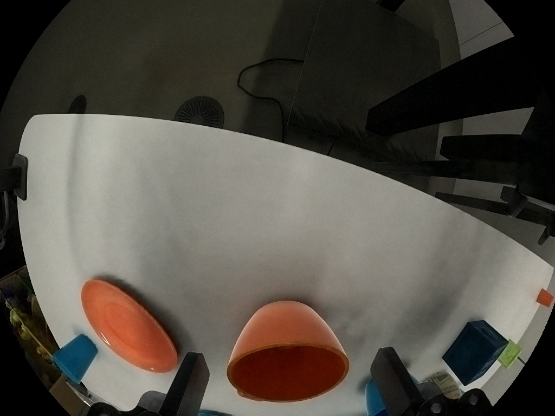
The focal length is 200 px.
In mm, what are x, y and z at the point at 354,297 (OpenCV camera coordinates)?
(47, 55, 110)

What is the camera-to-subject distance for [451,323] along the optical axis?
123 mm

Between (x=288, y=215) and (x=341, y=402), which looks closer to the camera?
(x=288, y=215)

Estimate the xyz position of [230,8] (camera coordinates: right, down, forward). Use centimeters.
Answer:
(-22.2, -93.3, 59.5)

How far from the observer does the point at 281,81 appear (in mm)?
678

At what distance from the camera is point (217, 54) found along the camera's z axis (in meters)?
0.646

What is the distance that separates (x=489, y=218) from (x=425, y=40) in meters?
0.785

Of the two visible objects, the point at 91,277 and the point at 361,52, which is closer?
the point at 91,277

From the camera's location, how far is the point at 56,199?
94mm

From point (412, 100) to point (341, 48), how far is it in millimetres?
345

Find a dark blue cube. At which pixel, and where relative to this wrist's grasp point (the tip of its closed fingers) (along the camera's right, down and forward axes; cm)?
(456, 349), offset (19.3, 8.5, 3.3)

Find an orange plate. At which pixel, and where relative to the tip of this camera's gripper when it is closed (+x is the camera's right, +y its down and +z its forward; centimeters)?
(133,319), offset (-11.4, 0.9, 1.9)

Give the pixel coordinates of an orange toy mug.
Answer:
(311, 366)

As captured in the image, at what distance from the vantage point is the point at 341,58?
0.485m

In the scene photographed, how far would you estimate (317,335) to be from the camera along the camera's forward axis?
72 mm

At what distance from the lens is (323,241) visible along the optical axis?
0.337ft

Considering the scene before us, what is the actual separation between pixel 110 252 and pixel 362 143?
60.8cm

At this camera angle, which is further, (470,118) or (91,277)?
(470,118)

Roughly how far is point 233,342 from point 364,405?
202 millimetres

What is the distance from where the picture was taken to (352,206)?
0.100 m
